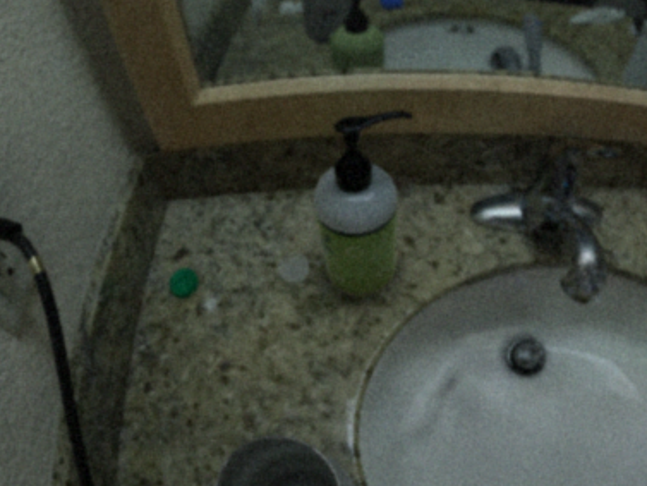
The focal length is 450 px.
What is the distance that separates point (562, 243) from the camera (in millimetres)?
438

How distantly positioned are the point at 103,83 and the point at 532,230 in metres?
0.473

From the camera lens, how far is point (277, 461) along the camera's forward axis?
311 mm

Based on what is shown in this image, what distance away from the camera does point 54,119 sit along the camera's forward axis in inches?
13.27

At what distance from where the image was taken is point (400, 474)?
0.414m

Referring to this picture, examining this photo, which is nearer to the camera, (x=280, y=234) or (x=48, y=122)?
(x=48, y=122)

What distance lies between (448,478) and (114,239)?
0.424 m

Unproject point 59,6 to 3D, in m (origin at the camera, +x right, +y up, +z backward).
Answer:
(-0.243, 0.211, -0.321)

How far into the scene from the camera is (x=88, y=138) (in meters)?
0.392

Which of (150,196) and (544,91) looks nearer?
(544,91)

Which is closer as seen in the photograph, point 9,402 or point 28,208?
point 9,402

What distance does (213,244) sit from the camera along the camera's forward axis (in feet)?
1.604

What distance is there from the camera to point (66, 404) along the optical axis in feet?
0.724

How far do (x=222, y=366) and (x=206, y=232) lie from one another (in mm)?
162

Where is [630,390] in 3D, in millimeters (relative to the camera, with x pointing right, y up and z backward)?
(381, -183, -448)

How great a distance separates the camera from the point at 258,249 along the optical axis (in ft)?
1.565

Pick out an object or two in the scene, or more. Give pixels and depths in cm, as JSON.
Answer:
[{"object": "power cord", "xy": [79, 447], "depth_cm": 22.1}, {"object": "soap pump bottle", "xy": [368, 244], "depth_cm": 35.7}, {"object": "metal tap", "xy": [507, 217], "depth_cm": 44.8}]

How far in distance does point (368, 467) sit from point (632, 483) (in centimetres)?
31.1
